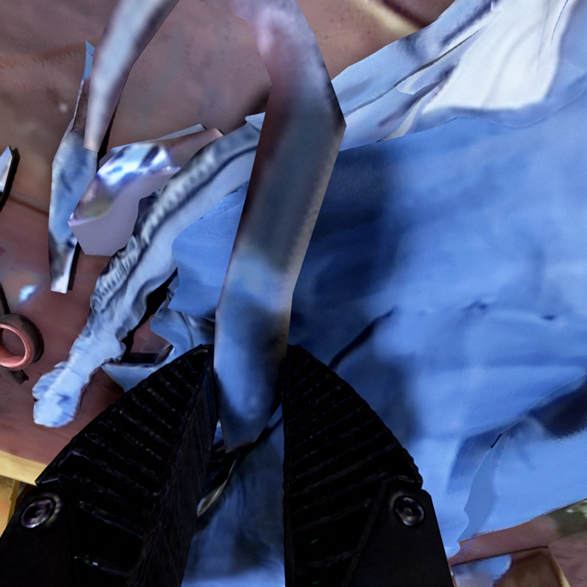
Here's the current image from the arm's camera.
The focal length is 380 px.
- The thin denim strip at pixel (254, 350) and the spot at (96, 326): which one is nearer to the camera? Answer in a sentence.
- That would be the thin denim strip at pixel (254, 350).
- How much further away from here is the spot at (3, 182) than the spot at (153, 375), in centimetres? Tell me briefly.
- 8.1 cm, approximately.
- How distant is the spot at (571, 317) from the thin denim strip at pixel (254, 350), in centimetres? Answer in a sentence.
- I'd say 14.0 cm.
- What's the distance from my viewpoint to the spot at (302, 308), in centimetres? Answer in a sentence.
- That's 15.8 cm.
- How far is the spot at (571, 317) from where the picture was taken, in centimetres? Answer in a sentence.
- It's 15.8 cm away.
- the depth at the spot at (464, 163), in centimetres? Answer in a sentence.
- I'd estimate 15.5 cm.
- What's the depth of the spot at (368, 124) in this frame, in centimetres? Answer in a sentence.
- I'd say 15.0 cm.
